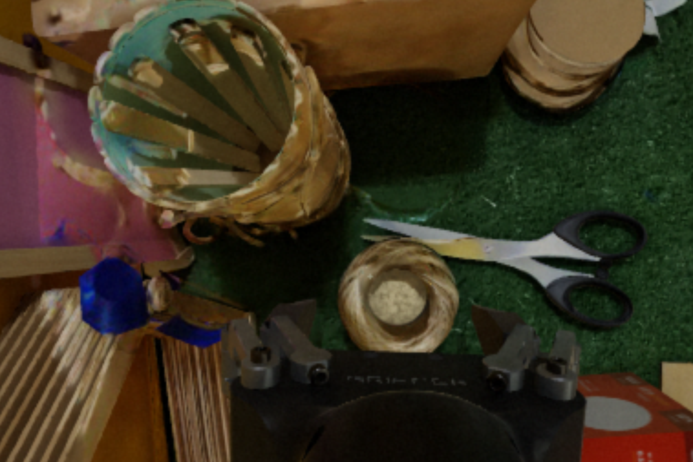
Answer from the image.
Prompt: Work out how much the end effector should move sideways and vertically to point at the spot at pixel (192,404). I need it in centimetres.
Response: left: 11.4 cm; down: 6.3 cm

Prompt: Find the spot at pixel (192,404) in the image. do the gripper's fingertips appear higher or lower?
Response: higher

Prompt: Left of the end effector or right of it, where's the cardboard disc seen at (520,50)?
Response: right

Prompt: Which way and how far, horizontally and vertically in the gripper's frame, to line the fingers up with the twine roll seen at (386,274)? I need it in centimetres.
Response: left: 0.3 cm; up: 1.1 cm

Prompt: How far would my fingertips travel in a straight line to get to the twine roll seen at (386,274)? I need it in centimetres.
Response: approx. 2.4 cm

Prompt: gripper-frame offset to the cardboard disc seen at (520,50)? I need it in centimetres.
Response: right: 6.8 cm; up: 13.4 cm; forward: 2.3 cm

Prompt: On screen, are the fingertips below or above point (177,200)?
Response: below

